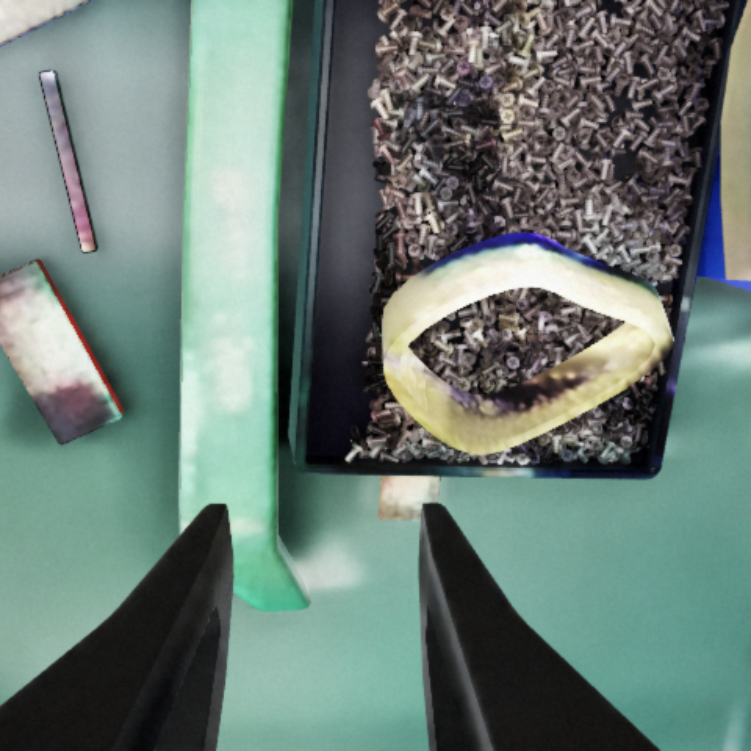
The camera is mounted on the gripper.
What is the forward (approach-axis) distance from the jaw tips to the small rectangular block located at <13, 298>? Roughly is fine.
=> ~4 inches
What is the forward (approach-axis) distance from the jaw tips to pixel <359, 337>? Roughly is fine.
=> ~4 inches
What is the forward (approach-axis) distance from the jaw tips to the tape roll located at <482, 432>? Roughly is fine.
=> ~3 inches
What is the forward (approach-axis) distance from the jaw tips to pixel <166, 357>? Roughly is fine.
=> ~4 inches
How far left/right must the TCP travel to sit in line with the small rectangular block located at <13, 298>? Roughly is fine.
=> left: 3 inches
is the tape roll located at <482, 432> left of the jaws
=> no
